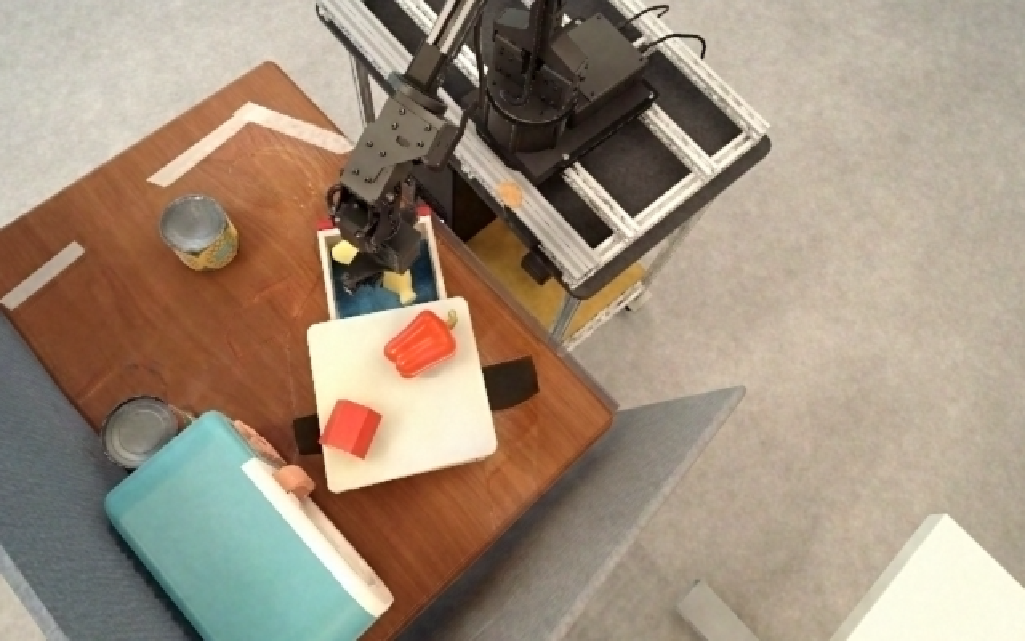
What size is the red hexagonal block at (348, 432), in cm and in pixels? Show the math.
True size ≈ 4.2 cm
Edge pixels: (340, 453), (360, 405)
Apparent size = √((360 − 340)² + (453 − 405)²) = 52 px
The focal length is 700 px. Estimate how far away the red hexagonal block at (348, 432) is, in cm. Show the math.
Depth = focal length × true size ÷ apparent size = 700 × 4.2 ÷ 52 = 56.5 cm
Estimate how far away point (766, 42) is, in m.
1.777
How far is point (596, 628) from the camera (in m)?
1.299
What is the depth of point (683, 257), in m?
1.561
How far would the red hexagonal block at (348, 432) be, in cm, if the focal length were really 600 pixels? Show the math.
Depth = focal length × true size ÷ apparent size = 600 × 4.2 ÷ 52 = 48.5 cm
